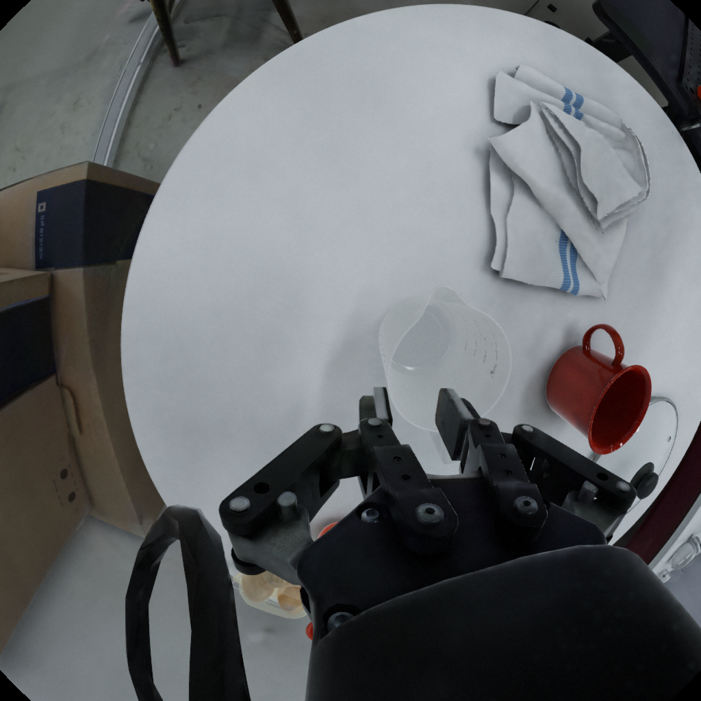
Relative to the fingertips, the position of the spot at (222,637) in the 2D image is lower.
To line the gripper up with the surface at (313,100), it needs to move 64 mm to the left.
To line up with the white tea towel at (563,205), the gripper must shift right.
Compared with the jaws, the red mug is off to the right.
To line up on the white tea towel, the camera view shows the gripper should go up.
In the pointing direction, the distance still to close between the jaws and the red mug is 99 mm.
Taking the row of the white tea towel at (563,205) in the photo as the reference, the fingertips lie below it.
